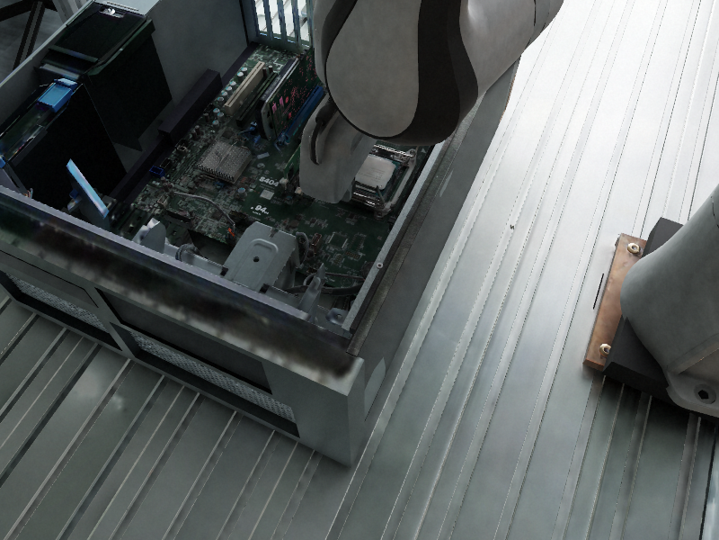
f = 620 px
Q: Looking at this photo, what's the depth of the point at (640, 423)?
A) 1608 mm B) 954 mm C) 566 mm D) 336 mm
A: C
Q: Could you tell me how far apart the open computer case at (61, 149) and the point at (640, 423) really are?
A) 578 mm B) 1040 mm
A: A
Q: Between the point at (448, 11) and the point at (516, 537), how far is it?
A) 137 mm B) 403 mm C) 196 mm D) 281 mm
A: B
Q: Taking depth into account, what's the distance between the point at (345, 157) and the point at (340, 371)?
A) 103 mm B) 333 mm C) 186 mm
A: C
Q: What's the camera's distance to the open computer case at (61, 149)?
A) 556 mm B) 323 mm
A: A
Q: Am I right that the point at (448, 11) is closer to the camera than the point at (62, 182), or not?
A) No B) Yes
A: B
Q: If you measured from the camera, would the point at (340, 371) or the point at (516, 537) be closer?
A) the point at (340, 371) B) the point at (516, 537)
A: A
